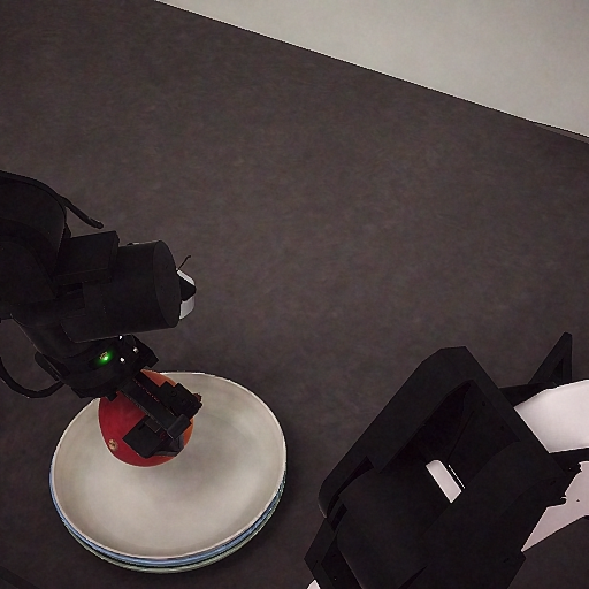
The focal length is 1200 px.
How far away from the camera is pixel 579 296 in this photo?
1198 mm

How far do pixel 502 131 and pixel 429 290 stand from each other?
0.281 m

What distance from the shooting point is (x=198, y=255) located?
4.122 ft

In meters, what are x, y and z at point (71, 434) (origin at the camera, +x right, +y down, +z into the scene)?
(-0.193, 0.121, 1.043)

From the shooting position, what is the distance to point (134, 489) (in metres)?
1.019

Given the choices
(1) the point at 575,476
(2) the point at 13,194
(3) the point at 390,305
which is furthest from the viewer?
(3) the point at 390,305

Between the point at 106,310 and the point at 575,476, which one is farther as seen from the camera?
the point at 106,310

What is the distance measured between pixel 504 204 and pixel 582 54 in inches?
7.40

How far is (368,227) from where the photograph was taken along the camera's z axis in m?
1.281

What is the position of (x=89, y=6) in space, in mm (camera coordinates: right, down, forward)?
(-277, -388, 1618)

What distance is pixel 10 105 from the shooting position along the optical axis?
1.459 m

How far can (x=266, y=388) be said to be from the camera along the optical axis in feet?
3.684

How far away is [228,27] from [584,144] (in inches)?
19.54

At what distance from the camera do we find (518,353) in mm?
1145

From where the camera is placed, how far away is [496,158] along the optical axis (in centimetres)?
135.9

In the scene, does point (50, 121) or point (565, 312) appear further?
point (50, 121)

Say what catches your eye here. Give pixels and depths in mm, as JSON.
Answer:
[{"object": "blue plate", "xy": [193, 560], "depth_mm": 950}]

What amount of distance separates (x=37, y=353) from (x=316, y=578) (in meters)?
0.431
